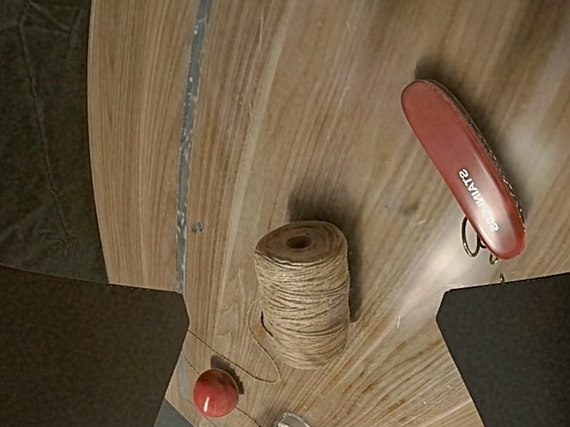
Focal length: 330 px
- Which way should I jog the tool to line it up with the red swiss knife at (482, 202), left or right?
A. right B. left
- A
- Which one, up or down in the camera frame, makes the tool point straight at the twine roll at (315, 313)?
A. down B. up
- A
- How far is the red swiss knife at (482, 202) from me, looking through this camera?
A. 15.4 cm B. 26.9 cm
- A
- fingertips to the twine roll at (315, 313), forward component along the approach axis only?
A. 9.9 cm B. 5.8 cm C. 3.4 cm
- A
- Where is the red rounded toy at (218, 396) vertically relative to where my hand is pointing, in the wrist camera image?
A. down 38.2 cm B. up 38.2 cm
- A
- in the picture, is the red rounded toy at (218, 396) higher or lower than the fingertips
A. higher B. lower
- B
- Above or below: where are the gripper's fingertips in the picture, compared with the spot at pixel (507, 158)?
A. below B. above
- A
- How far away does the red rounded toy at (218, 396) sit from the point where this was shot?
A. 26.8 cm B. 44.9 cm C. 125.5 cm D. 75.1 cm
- B
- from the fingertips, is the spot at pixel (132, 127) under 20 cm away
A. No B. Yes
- A
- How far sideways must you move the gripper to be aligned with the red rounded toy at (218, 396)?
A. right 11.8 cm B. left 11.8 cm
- B
